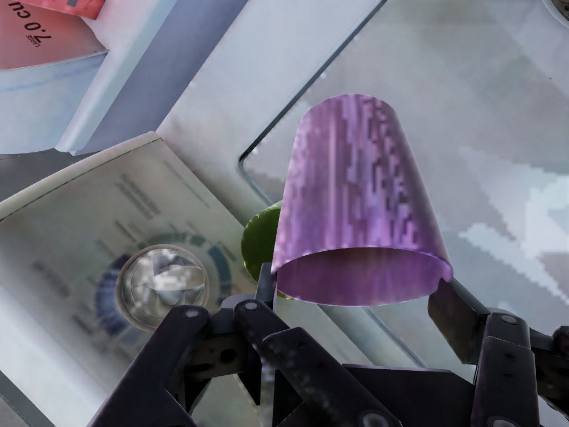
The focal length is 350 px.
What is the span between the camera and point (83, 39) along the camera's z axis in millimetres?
340

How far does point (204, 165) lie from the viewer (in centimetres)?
35.3

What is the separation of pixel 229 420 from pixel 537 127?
1.026 feet

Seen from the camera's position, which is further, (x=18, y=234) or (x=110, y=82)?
(x=110, y=82)

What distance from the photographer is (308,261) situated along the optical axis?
18.6cm

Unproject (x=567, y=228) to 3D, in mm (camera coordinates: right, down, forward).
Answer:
(221, 12, 275)

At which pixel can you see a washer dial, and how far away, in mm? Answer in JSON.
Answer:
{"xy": [159, 291], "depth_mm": 259}

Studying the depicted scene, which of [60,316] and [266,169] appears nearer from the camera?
[60,316]

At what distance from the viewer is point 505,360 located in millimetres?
89

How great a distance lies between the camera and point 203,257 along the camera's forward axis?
30.3 cm

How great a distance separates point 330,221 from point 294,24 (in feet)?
0.74

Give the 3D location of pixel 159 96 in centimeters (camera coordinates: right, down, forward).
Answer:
(-16.8, -15.7, 47.4)

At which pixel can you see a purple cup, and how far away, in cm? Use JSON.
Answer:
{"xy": [327, 230], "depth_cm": 12.6}

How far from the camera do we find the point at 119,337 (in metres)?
0.25

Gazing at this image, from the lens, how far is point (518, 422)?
0.07m

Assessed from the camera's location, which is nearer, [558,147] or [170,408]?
[170,408]

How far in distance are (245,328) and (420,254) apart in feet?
0.33

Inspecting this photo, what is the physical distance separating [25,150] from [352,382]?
0.44 meters

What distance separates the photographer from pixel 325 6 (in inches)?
10.98
